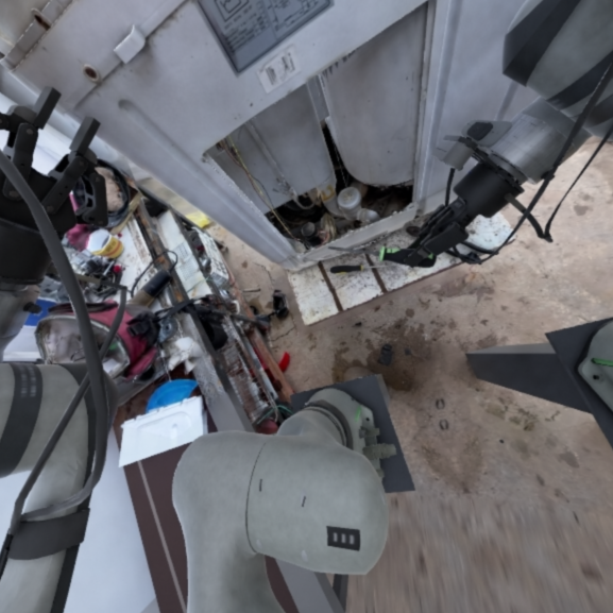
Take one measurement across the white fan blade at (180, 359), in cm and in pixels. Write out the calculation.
Actual size ~ 11.5 cm
Edge pixels: (172, 369), (194, 342)
Size in pixels = sqrt((194 - 172)**2 + (369 - 342)**2) = 35 px
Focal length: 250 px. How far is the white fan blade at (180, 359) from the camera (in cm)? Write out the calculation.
Distance = focal length * actual size / size in pixels = 250 * 11.5 / 35 = 82.1 cm
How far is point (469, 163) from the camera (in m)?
0.526
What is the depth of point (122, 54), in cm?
23.5
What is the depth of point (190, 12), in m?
0.228
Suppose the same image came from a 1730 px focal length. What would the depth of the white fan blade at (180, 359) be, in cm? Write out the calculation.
Distance = focal length * actual size / size in pixels = 1730 * 11.5 / 35 = 568.4 cm
